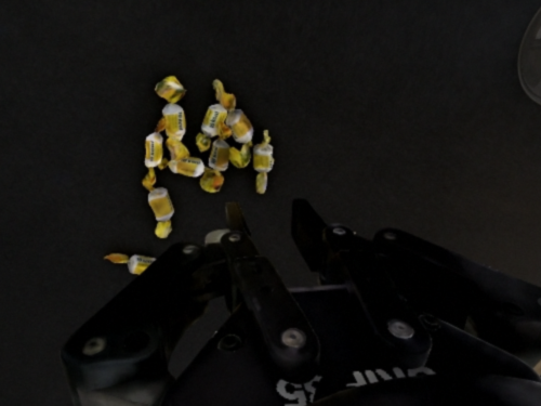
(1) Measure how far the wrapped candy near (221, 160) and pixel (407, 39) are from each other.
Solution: 165 mm
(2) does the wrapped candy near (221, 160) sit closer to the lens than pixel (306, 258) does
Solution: no
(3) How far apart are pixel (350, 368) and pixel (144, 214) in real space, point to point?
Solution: 221 mm
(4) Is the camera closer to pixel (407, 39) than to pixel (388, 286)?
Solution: no
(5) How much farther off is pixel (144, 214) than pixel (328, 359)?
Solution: 179 mm
